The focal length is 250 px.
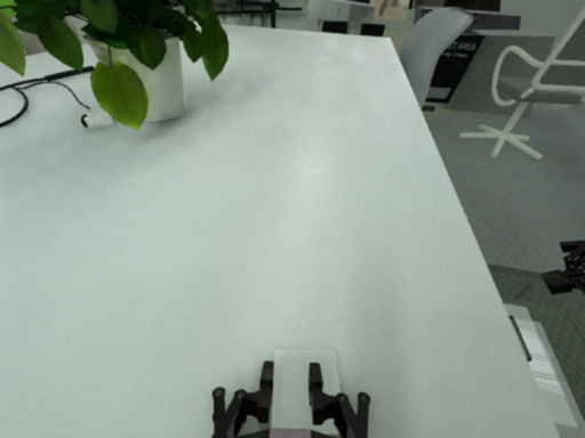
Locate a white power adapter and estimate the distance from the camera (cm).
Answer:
(93, 120), 45.0 cm

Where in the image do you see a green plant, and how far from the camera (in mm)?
(142,39), 370 mm

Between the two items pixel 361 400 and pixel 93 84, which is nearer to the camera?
pixel 361 400

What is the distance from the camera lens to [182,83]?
1.618 ft

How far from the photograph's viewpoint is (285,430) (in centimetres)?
12.6

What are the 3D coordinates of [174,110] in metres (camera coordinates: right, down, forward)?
(-0.230, -0.213, 0.495)

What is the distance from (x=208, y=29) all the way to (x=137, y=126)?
0.692ft

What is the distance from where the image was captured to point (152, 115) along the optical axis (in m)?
0.48

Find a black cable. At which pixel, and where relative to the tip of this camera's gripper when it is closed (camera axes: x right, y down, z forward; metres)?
[25, 106], offset (-0.526, -0.331, 0.325)

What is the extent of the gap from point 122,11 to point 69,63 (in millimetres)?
116

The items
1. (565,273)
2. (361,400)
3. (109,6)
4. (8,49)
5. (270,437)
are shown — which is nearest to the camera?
(270,437)

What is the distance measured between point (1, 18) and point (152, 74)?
0.18m

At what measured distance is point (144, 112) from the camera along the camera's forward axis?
1.296 ft

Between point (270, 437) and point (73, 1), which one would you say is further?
point (73, 1)

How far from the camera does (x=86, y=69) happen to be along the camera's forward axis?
2.282ft

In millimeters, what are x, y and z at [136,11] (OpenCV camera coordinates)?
(-219, -291, 357)

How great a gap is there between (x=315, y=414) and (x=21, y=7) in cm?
59.3

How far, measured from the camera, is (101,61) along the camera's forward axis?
42.0cm

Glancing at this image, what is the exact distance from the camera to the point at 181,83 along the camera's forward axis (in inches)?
19.21

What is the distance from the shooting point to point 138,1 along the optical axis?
35.2cm
